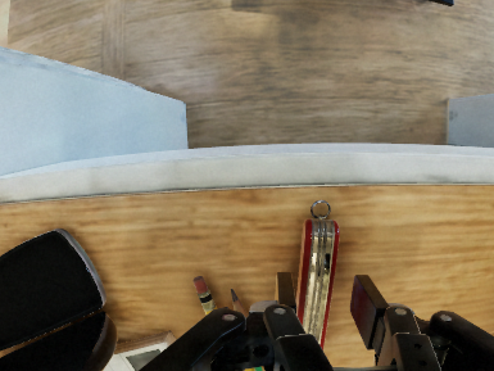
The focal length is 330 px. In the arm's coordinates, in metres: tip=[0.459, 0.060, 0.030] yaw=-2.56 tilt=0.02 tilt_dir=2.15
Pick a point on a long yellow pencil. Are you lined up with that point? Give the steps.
Long yellow pencil: pixel (204, 297)
Spot straight below the gripper: (320, 286)
Error right in the image ≈ -0.064 m
Error up in the image ≈ -0.015 m
Image right, in the arm's axes = (cos(yaw), sin(yaw)) = (cos(-2.56), sin(-2.56)) = (-0.836, -0.549)
Image up, in the arm's axes = (-sin(yaw), cos(yaw)) = (0.549, -0.836)
Move = error right * image right + error up * image up = -0.064 * (-0.836, -0.549) + (-0.015) * (0.549, -0.836) = (0.045, 0.048) m
New position = tip + move = (0.459, 0.060) + (0.045, 0.048) = (0.504, 0.108) m
Length of the move = sqrt(0.045^2 + 0.048^2) = 0.066 m
Lined up (within 0.02 m)? 0.066 >= 0.02, so no
